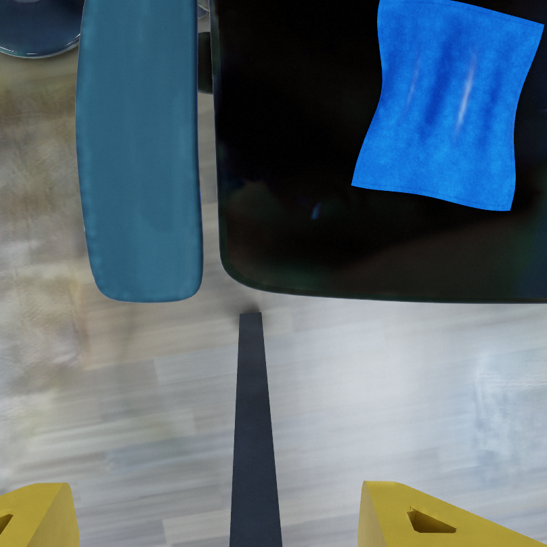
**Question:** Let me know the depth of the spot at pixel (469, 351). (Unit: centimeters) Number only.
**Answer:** 133.9

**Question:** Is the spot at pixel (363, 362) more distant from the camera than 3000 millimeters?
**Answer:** no

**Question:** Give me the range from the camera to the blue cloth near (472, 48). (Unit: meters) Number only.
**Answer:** 0.686

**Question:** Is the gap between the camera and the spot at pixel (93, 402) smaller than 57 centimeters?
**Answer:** no

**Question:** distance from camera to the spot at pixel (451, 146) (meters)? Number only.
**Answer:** 0.703

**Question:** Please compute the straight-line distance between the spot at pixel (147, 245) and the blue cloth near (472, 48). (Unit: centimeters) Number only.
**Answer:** 41.0

